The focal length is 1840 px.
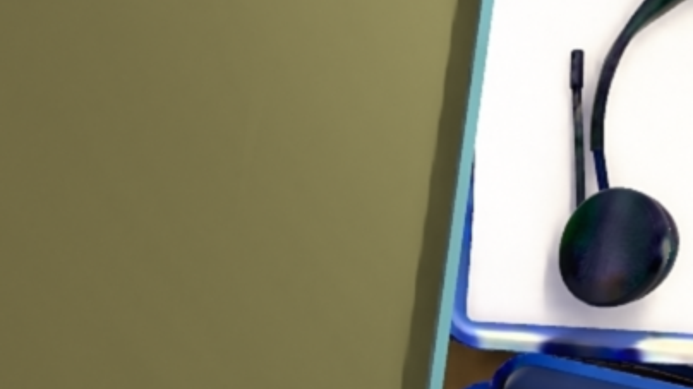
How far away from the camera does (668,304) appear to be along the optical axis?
3.383 ft

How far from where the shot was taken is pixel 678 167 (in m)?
1.038

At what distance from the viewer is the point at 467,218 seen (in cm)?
103.6

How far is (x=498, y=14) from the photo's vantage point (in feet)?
3.439

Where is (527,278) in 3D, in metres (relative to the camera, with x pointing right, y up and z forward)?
(0.102, -0.047, 1.035)

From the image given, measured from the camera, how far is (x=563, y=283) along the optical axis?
103.4 cm

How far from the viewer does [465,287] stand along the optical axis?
1033mm

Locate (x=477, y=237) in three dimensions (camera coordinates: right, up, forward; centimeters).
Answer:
(7.4, -2.4, 103.8)

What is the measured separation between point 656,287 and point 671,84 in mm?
122

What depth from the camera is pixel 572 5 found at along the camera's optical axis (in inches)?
41.23

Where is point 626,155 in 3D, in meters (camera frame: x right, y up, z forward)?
(0.159, 0.022, 1.039)

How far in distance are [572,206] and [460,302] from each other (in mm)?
84

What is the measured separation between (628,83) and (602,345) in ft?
0.504

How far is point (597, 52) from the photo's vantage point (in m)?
1.045

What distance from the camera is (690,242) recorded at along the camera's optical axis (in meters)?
1.034
